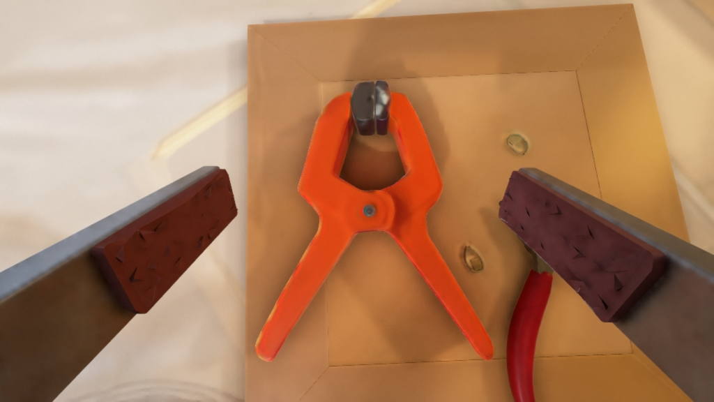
1. Depth reading at the orange spring clamp at 404,198?
A: 0.264 m
B: 0.565 m
C: 0.124 m
D: 1.205 m
C
2. Camera distance of pixel 399,188?
A: 0.576 m
B: 0.346 m
C: 0.125 m
D: 0.208 m
C
3. camera to the red handled pliers at 517,343 distance pls
A: 0.084 m
B: 0.056 m
C: 0.125 m
D: 0.187 m
C
4. Is pixel 248,72 more in the foreground than pixel 348,312?
A: No
B: Yes
A
5. Work out how far pixel 647,112 is from the camera's viewpoint.
A: 0.020 m
B: 0.040 m
C: 0.077 m
D: 0.151 m
D
6. How far away from the viewer does pixel 475,249 sit?
A: 0.072 m
B: 0.278 m
C: 0.141 m
C
7. How far does pixel 356,95 lie from the point of view of this shot?
A: 0.070 m
B: 0.132 m
B
